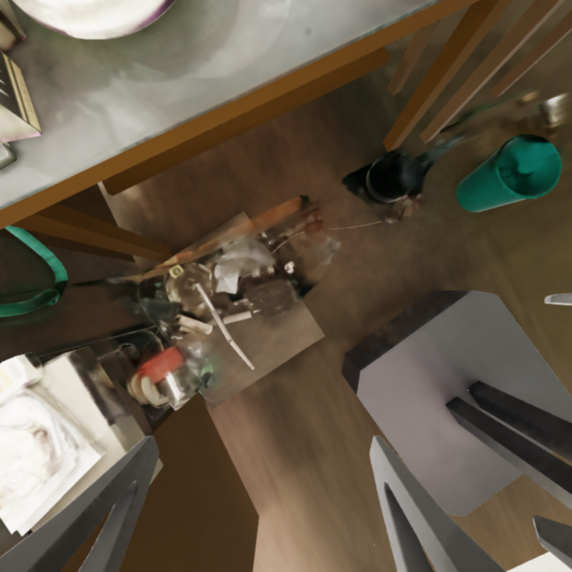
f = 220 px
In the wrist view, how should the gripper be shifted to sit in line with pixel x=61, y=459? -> 32.8 centimeters left / 26.3 centimeters down
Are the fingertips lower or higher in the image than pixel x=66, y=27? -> Lower
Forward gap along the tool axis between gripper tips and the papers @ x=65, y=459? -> 14.0 centimeters
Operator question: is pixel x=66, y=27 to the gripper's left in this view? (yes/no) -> Yes
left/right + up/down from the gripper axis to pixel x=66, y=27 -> 20.1 centimeters left / 25.3 centimeters up
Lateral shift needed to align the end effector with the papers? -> 32.2 centimeters left
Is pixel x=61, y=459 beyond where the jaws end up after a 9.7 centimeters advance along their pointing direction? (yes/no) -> Yes
